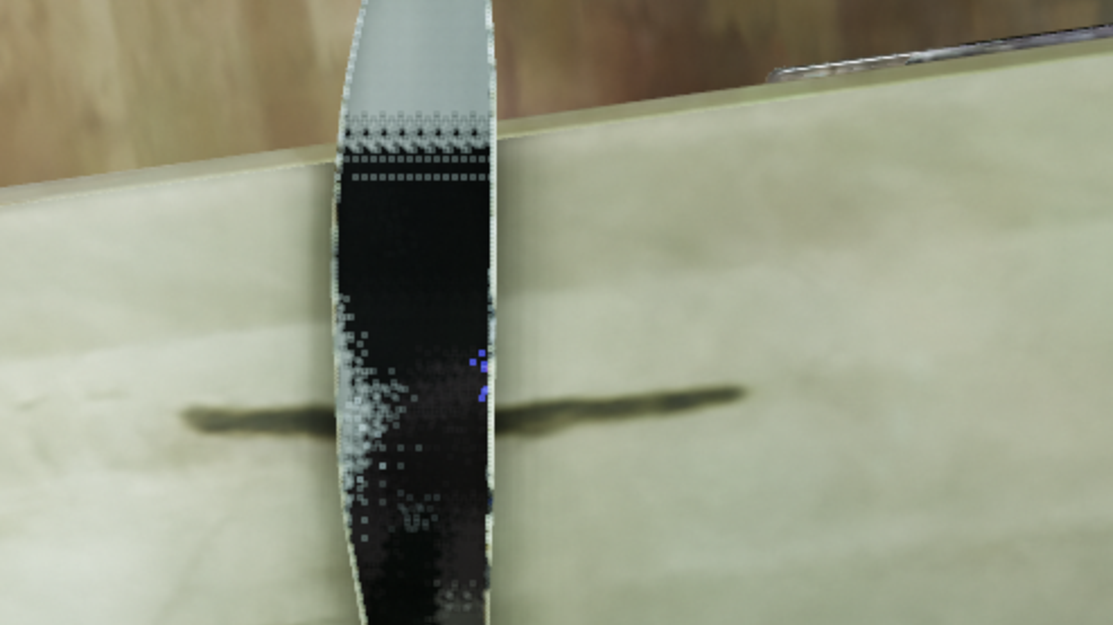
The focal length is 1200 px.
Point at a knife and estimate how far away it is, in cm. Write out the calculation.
Location: (405, 443)
Endpoints: (336, 428), (494, 428)
Size in the image = 494 − 336 = 158 px
Physical size ≈ 2.2 cm
Distance = focal length × physical size ÷ size in the image = 1200 × 2.2 ÷ 158 = 16.7 cm
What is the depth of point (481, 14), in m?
0.157
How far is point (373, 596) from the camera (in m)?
0.170
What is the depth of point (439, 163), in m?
0.160
